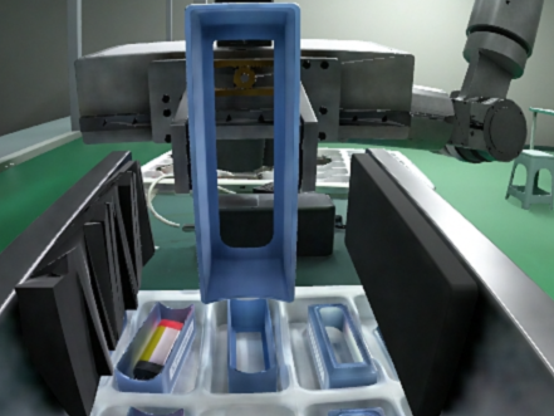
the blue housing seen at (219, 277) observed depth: 13.8 cm
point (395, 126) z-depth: 21.5 cm
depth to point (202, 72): 12.1 cm
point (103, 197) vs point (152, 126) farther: point (152, 126)
